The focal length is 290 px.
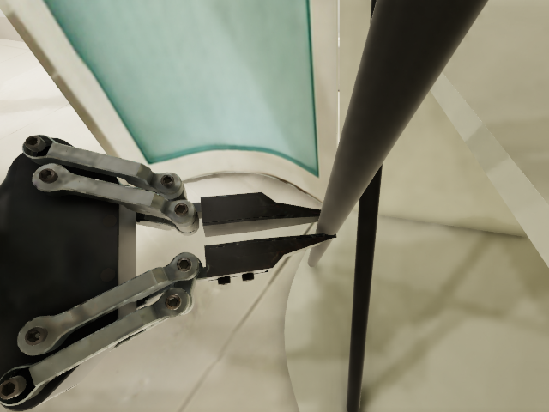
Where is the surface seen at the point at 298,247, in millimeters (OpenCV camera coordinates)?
(10, 18, 123)

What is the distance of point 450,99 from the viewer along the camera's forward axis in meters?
0.077

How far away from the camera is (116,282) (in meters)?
0.103

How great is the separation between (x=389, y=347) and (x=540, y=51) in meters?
0.244

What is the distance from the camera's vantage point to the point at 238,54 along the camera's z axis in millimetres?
338

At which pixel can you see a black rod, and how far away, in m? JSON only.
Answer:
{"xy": [384, 85], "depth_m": 0.036}

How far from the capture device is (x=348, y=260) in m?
0.317

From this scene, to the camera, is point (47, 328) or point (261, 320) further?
point (261, 320)

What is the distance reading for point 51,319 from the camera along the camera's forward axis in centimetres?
9.1

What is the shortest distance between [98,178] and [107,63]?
327 mm

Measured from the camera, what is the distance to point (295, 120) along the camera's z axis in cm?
34.7

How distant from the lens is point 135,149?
45.1 cm

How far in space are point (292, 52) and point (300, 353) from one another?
0.946 feet

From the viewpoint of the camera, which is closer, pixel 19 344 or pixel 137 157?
pixel 19 344

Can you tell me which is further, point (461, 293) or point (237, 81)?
point (237, 81)

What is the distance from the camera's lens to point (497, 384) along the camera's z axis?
0.221m

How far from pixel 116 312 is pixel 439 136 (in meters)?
0.271

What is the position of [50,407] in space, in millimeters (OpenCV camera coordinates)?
(-228, 205, 303)
